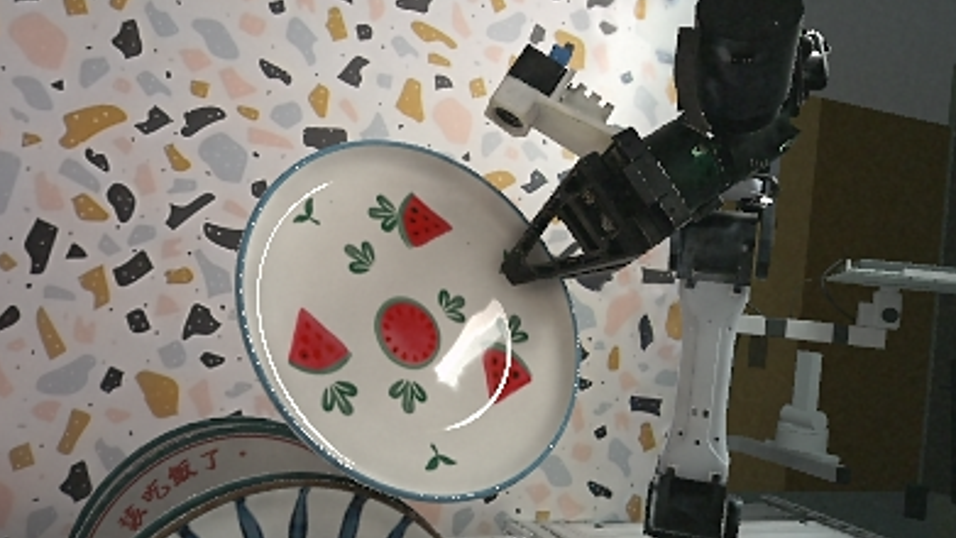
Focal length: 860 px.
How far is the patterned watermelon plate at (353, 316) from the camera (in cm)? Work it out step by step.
Physical span: about 20.7 cm
Edge pixels: (271, 186), (544, 459)
Apparent span = sqrt((544 - 271)^2 + (459 - 186)^2) = 386 px
Depth = focal length * physical span / apparent span = 860 * 20.7 / 386 = 46.1 cm
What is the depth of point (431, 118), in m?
1.136
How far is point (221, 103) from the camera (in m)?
1.028
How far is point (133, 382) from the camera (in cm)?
98.3
